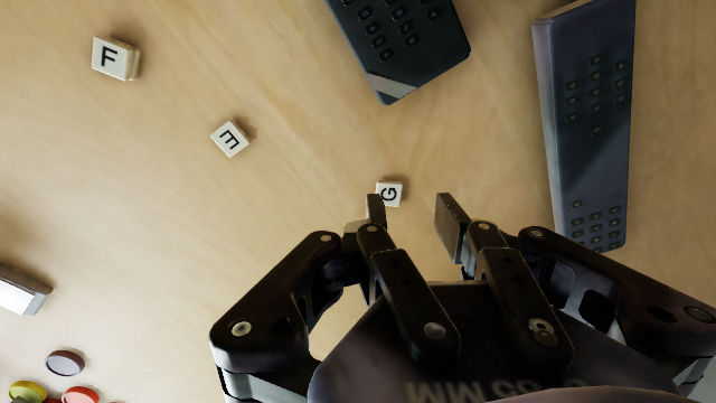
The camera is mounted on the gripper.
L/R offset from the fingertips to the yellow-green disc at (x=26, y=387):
0.339 m to the left
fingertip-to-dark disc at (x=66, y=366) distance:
0.349 m
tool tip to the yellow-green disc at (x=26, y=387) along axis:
0.055 m
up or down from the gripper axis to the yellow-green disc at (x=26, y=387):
down
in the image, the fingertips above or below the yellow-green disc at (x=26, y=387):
above
